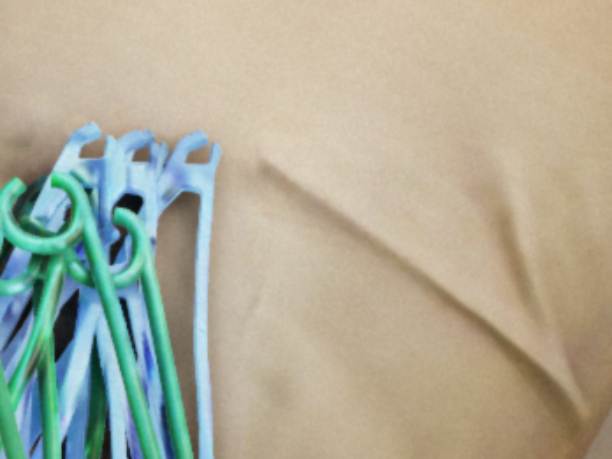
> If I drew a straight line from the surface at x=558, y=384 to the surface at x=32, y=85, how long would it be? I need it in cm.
32.6
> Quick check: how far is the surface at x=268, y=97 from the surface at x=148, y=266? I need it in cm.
13.9
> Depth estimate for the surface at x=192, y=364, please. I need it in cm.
51.9
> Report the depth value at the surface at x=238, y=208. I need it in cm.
55.6
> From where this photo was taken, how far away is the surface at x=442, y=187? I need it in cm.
58.0
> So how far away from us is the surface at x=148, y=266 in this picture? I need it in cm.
49.6
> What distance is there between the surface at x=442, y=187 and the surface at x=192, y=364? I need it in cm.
17.3
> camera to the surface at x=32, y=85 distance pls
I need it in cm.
56.9
